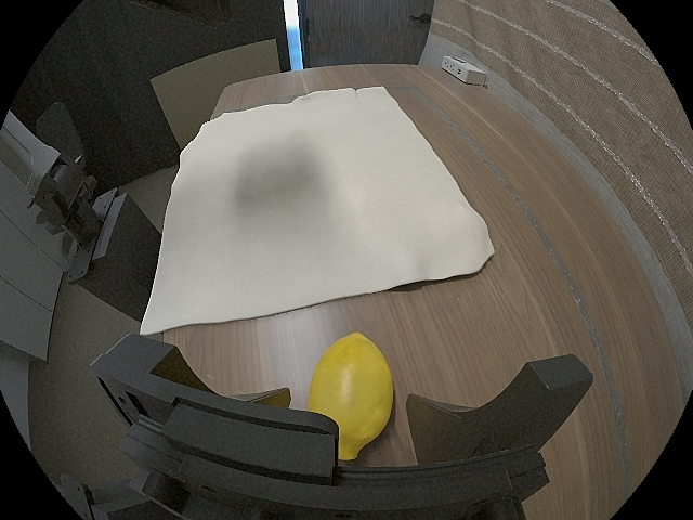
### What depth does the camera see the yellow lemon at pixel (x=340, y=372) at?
around 0.146 m

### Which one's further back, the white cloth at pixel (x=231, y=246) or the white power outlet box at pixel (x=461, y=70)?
the white power outlet box

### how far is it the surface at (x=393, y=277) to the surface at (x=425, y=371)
around 0.089 m

